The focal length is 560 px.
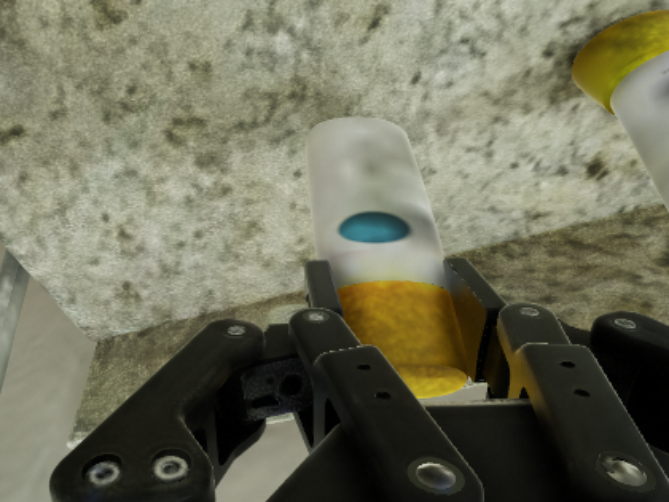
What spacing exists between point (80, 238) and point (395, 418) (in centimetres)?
26.7

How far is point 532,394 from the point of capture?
102 mm

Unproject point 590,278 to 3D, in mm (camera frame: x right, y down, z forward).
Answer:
(124, 15, 293)

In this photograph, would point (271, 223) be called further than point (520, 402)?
Yes

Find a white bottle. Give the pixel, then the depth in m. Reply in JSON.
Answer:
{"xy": [367, 160], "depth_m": 0.203}

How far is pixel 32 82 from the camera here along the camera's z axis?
24.5 cm

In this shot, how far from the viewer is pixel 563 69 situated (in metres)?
0.265

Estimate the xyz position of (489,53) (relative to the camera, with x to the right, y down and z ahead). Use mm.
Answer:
(64, -83, 257)

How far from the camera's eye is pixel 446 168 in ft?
0.959

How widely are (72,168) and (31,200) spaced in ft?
0.110

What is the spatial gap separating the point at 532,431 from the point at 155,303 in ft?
0.932

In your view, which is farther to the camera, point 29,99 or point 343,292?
point 29,99

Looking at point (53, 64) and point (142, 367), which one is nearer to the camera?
point (53, 64)

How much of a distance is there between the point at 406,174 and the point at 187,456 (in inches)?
5.51

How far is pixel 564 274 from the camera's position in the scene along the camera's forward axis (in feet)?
0.978

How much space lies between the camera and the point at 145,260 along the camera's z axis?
31.7 centimetres

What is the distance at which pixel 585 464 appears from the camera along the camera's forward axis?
0.261 ft

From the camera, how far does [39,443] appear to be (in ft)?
1.067
